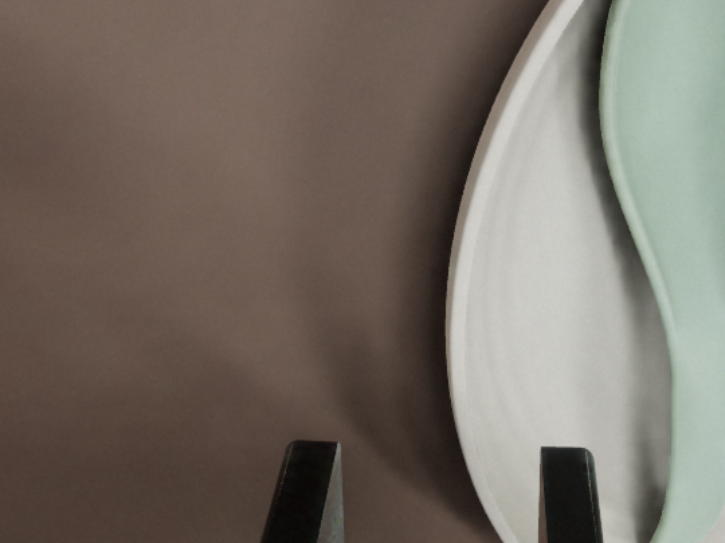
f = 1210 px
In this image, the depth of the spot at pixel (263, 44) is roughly 21.0cm.
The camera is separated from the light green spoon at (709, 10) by 22.1cm.
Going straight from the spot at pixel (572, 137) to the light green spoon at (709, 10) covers 3.4cm.
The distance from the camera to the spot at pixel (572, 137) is 22.8cm.
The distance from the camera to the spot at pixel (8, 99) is 20.1cm.
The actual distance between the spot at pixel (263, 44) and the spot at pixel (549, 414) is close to 9.8cm.
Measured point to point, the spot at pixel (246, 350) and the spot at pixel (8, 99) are 6.3cm apart.
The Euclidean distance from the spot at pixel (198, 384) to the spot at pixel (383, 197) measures 5.0cm.
